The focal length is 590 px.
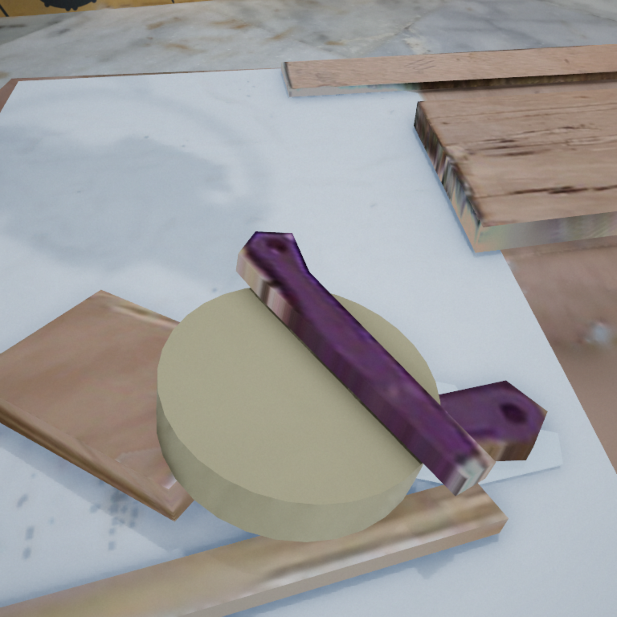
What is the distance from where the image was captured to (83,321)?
254 millimetres

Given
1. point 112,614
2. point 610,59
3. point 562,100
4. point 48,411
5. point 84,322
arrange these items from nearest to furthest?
point 112,614 → point 48,411 → point 84,322 → point 562,100 → point 610,59

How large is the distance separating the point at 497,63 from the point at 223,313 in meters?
0.354

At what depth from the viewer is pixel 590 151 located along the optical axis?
0.358m

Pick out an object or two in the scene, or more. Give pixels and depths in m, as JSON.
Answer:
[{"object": "narrow wooden strip", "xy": [582, 56], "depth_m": 0.473}, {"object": "beige disc", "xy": [249, 457], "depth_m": 0.179}, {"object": "purple tapered bar", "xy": [323, 333], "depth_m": 0.212}, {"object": "wooden plank", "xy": [516, 188], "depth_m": 0.331}]

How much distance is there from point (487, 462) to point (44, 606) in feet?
0.480

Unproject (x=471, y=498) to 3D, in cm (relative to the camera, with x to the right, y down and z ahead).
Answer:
(5.9, 6.8, 21.3)

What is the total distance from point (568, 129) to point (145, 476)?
329 mm

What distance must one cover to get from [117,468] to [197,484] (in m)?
0.036

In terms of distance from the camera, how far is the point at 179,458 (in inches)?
7.27

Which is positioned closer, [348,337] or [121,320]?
[348,337]

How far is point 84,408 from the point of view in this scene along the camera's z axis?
216mm

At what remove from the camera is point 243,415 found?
0.625 feet

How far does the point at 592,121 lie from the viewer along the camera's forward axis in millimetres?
381

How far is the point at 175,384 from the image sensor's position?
19.5 cm

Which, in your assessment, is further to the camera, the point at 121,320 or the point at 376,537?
the point at 121,320

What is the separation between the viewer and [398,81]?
440 mm

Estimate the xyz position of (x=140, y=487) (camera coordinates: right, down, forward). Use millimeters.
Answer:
(-57, 61, 201)
